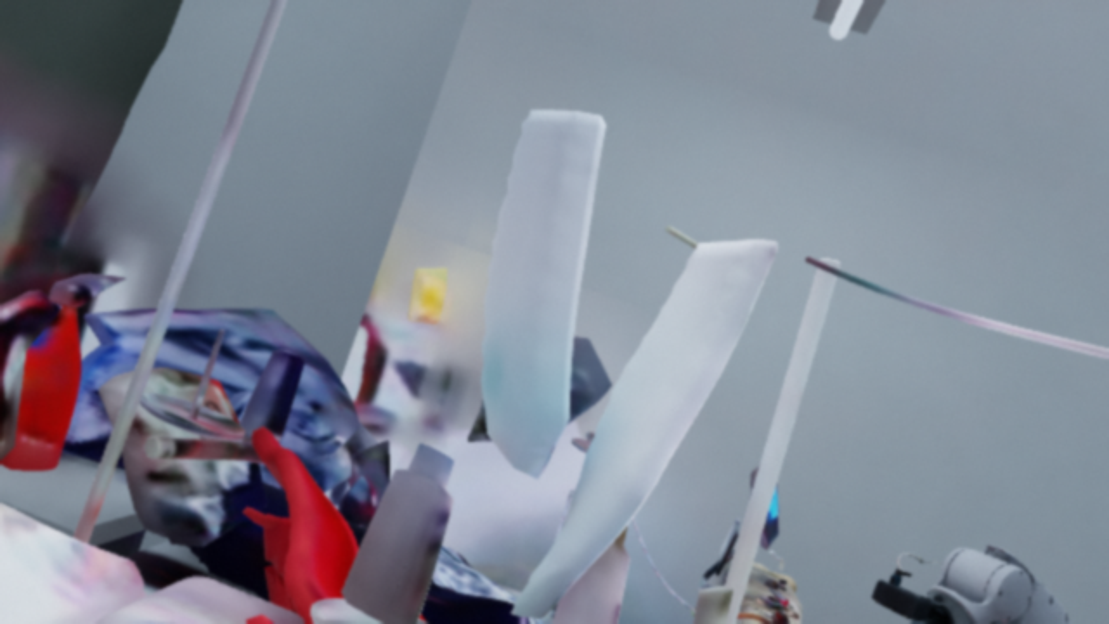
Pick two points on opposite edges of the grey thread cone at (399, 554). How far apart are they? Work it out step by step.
Physical size ≈ 11.0 cm
Endpoints: (374, 618), (441, 452)
Size in the image = sqrt((441 - 374)^2 + (618 - 452)^2) = 179 px
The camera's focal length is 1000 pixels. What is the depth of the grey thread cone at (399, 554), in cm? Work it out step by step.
Distance = focal length * physical size / size in the image = 1000 * 11.0 / 179 = 61.5 cm
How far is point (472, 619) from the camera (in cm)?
134.8
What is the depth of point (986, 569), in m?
1.378
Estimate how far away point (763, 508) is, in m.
0.699
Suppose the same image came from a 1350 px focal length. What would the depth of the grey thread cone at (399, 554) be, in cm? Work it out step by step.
Distance = focal length * physical size / size in the image = 1350 * 11.0 / 179 = 83.0 cm
